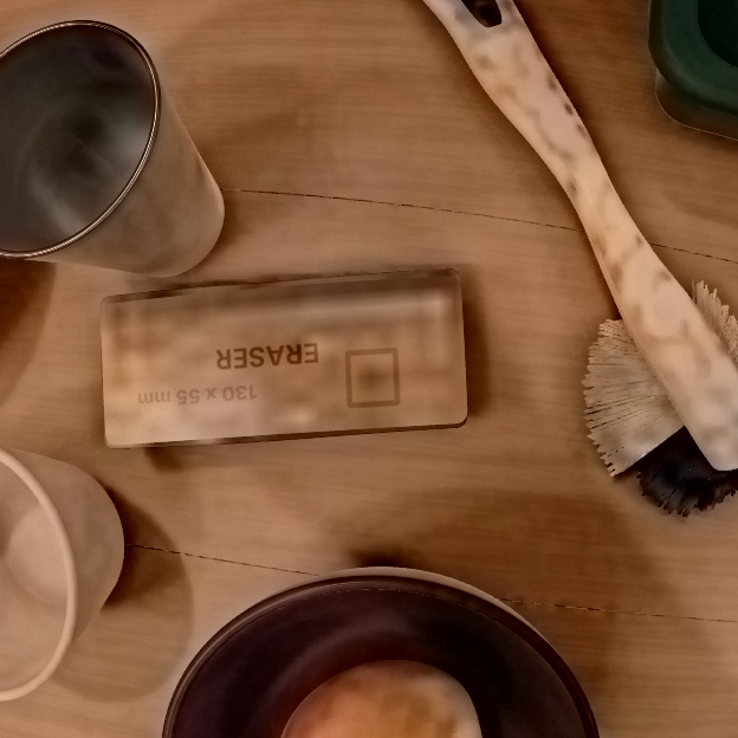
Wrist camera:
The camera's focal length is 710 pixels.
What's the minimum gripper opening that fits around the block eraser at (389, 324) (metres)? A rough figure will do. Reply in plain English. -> Just about 0.05 metres.
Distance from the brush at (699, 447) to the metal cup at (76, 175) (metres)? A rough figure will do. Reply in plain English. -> I get 0.24 metres.
